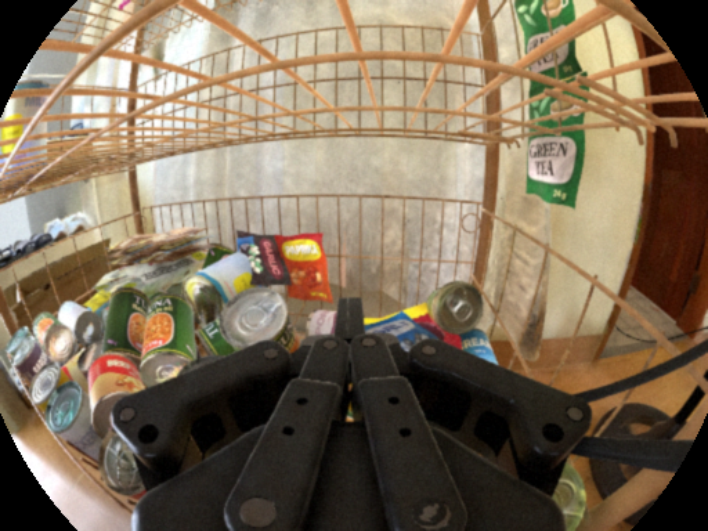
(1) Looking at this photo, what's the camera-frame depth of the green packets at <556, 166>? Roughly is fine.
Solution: 15 centimetres.
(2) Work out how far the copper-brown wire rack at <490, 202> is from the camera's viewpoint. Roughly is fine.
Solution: 31 centimetres.
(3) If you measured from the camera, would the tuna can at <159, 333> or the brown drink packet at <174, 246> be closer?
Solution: The tuna can.
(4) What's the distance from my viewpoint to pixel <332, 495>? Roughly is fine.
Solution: 3 centimetres.
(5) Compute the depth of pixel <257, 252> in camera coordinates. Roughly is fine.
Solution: 33 centimetres.
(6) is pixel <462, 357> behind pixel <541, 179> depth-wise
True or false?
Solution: False.
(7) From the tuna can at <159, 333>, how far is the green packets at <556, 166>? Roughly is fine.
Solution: 34 centimetres.
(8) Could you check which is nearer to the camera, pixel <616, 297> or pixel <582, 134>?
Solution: Pixel <616, 297>.
